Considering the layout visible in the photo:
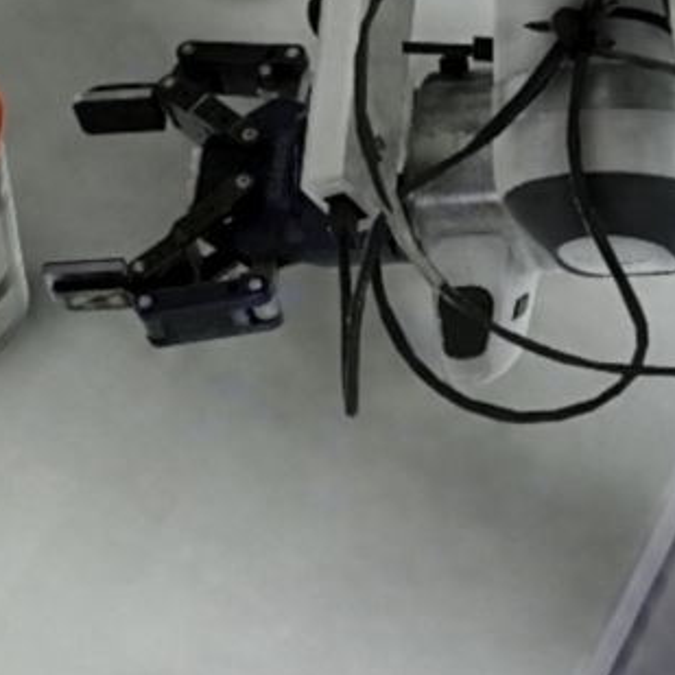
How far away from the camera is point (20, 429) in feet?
9.578

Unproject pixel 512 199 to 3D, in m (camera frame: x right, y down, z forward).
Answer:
(0.070, -0.055, 2.709)

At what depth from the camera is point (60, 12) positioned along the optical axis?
10.017ft

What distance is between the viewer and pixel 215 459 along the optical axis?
2.904 meters

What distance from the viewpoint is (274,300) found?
2.818m

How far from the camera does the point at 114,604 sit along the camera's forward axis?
2864 millimetres

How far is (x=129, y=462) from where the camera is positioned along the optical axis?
290.6cm

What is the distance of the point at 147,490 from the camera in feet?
9.504

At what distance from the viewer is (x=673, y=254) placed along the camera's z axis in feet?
8.905

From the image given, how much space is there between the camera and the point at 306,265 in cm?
296.2

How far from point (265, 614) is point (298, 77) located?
0.232 m

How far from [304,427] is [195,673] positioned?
0.133 metres

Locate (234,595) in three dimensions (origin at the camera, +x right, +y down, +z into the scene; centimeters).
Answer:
(-4.4, 11.0, 286.3)

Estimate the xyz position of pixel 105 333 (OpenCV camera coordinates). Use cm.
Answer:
(-10.1, -0.2, 294.7)
